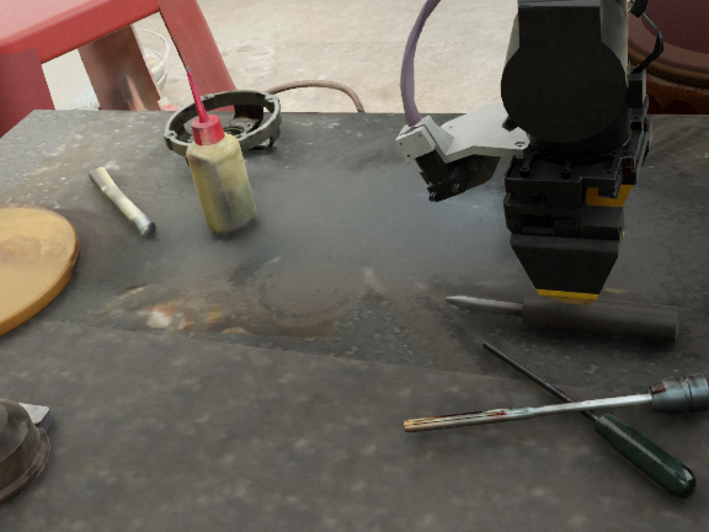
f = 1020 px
what is distance of the dark brown motor cover located at <3, 441> to the camera From the viewpoint of this photo, the dark brown motor cover located at <3, 441> is 61.5 cm away.
Depth-wise, which is further back, the spot at <192, 456> or the green handled screwdriver located at <680, 487>? Of the spot at <192, 456> and the green handled screwdriver located at <680, 487>, the one farther from the camera is the spot at <192, 456>.
From the camera, how far is the grey round metal motor housing located at <251, 104>? From the lens, the grey round metal motor housing located at <251, 104> is about 96.8 cm away.
Tell me which of the spot at <549, 249> and the spot at <76, 256> is more distant from the lens. Of the two, the spot at <549, 249> and the spot at <76, 256>, the farther is the spot at <76, 256>.
Estimate the distance from the camera to the beige squeeze bottle located at <232, 205>. The camera is separated from the beige squeeze bottle located at <232, 205> by 80.4 cm.
